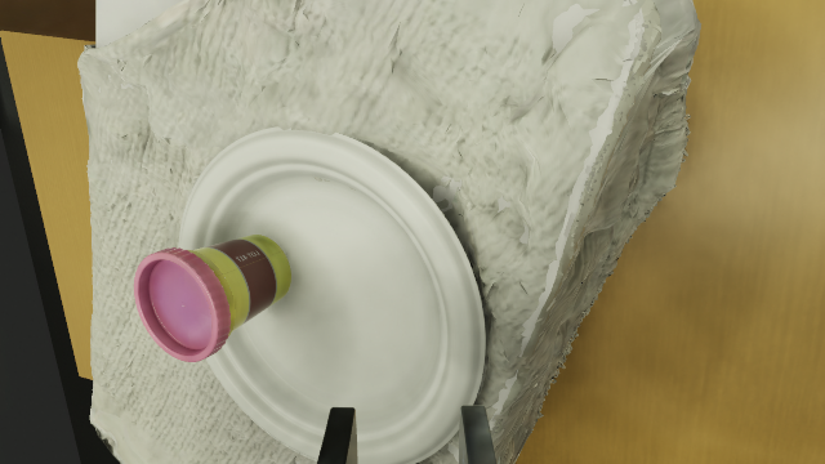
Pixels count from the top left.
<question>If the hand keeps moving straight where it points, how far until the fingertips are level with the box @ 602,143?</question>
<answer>approximately 0.052 m</answer>
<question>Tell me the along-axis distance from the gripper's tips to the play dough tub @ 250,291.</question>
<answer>approximately 0.081 m</answer>
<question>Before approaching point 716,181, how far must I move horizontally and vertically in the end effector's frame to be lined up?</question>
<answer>right: 0.187 m and up: 0.037 m</answer>
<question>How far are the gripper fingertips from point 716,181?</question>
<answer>approximately 0.255 m</answer>
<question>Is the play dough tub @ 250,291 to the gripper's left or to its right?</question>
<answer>left</answer>
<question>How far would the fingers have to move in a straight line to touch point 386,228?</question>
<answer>approximately 0.095 m</answer>
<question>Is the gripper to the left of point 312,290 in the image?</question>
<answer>nope</answer>
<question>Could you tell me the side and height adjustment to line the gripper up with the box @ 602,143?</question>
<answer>right: 0.067 m and up: 0.078 m</answer>
